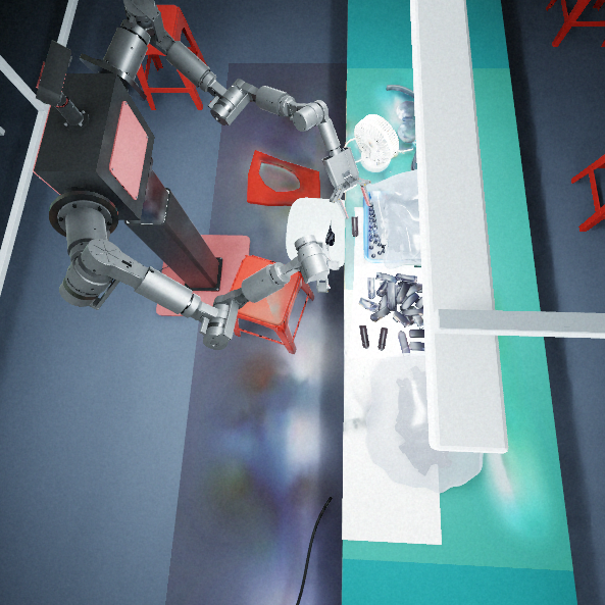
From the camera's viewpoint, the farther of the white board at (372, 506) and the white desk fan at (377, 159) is the white desk fan.
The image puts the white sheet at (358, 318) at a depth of 1.4 m.
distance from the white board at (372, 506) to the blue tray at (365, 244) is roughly 0.8 m
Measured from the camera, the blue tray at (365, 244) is 1.5 m away.
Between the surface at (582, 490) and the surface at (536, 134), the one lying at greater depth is the surface at (536, 134).
